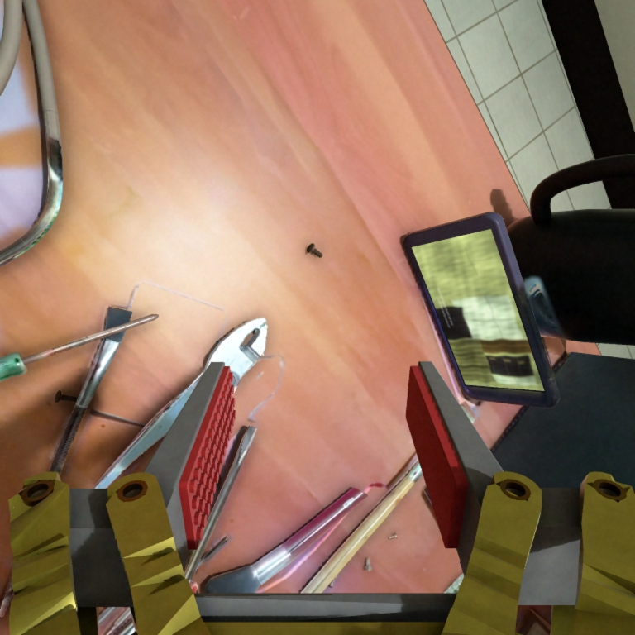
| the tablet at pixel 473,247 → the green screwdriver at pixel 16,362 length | 29.5 centimeters |
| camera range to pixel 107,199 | 27.3 centimeters |
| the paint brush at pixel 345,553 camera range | 35.0 centimeters |
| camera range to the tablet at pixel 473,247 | 32.5 centimeters |
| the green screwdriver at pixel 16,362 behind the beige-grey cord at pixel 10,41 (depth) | 4.0 centimeters |
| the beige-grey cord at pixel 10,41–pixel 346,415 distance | 30.0 centimeters |
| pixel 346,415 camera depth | 35.7 centimeters |
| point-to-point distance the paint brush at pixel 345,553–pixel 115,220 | 29.0 centimeters |
